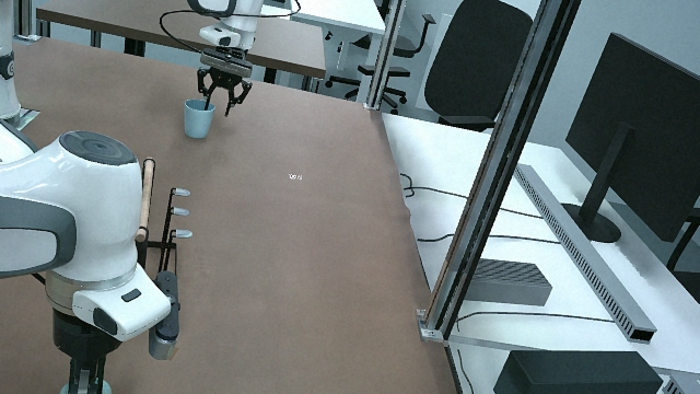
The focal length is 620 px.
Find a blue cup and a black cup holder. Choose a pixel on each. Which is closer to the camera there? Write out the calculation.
Blue cup: pixel (198, 128), depth ~ 159.2 cm
Black cup holder: pixel (147, 175), depth ~ 102.0 cm
Compare the depths: 102.0 < 159.2
Closer to the camera: black cup holder
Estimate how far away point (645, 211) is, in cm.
150.9
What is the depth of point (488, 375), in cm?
108.0
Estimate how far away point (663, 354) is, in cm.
126.9
